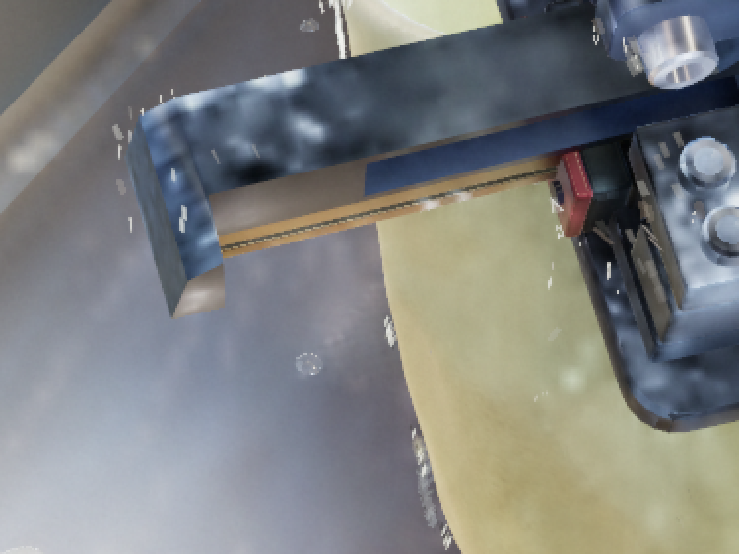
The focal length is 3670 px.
As the crow flies, the surface at (505, 359) to the surface at (292, 495) is 11.1 cm.
The 3D distance between the surface at (410, 507) and the surface at (704, 482) comes to 11.3 cm.
The 3D distance between the surface at (724, 468) and the surface at (726, 251) comes to 11.9 cm.
Looking at the surface at (704, 482) and the surface at (292, 495), what sits nearer the lens is the surface at (704, 482).
From the lens, the surface at (724, 468) is about 44.9 cm away.
The surface at (410, 507) is at a depth of 55.7 cm.
Between the surface at (726, 251) and the surface at (505, 359), the greater distance from the camera belongs to the surface at (505, 359).
From the lens, the surface at (247, 133) is about 33.5 cm away.
